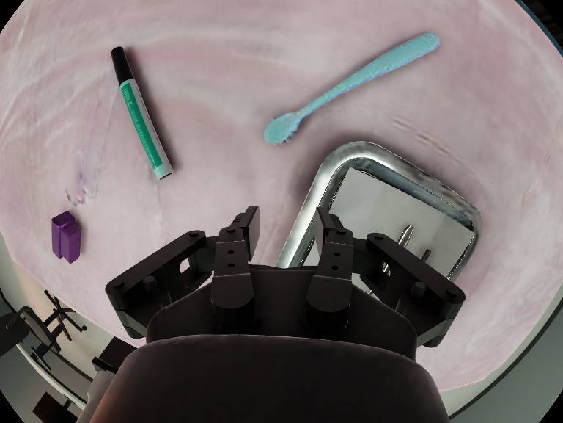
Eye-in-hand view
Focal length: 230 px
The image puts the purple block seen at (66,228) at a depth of 0.199 m.
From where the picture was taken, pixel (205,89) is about 0.164 m away.
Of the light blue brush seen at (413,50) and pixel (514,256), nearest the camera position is the light blue brush seen at (413,50).
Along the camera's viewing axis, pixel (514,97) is 0.133 m out.
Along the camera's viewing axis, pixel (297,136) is 0.174 m out.
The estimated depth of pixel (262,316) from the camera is 0.062 m.
